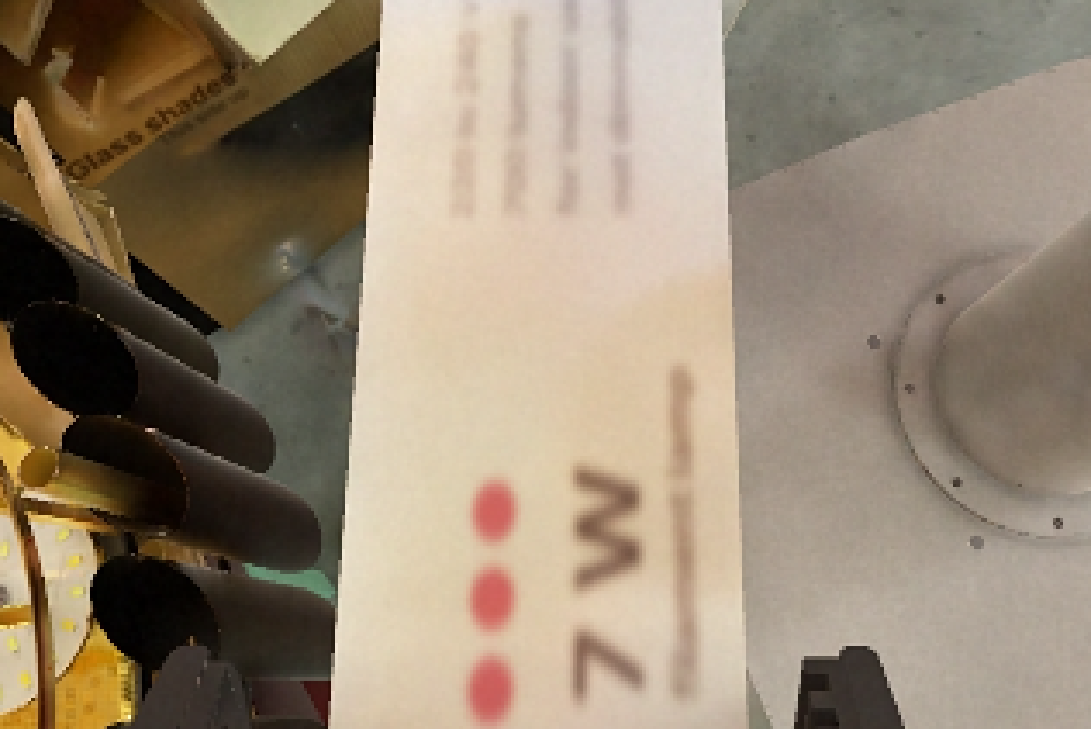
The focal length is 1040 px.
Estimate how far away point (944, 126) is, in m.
0.971
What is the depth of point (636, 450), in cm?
10.4
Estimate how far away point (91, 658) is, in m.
0.384
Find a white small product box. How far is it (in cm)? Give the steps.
Position in the image: (502, 236)
Endpoints: (362, 301), (731, 288)
Apparent size = √((731 - 362)² + (301 - 288)²) = 369 px
True size ≈ 3.9 cm
Depth = focal length · true size / apparent size = 1040 · 3.9 / 369 = 11.0 cm
